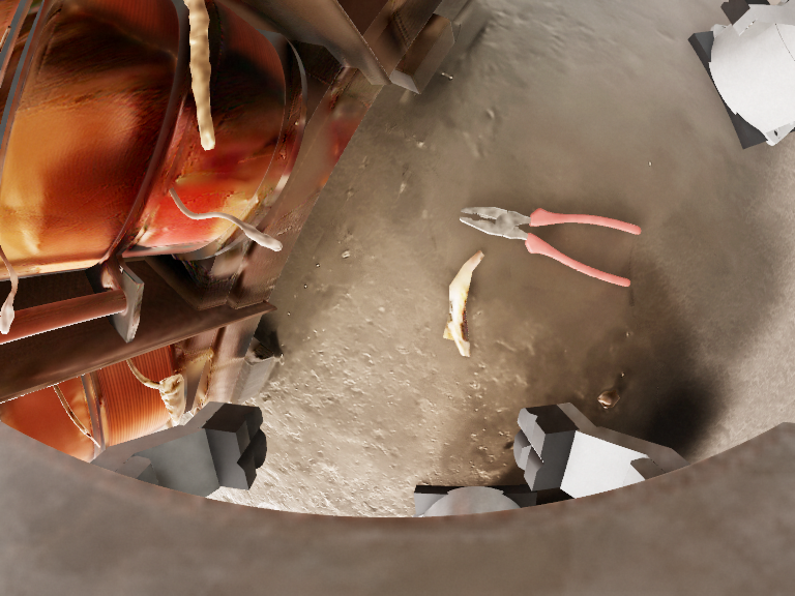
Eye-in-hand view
Q: What is the projected distance from the fingertips to the long thin curved scrap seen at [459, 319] along the approach direction in cm?
A: 30.3 cm
Q: To aim at the red handled pliers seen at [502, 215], where should the TCP go, across and up or down in cm?
A: right: 12.3 cm, up: 8.0 cm
Q: Along the approach axis only, how far from the fingertips to the red handled pliers in cm?
A: 28.7 cm
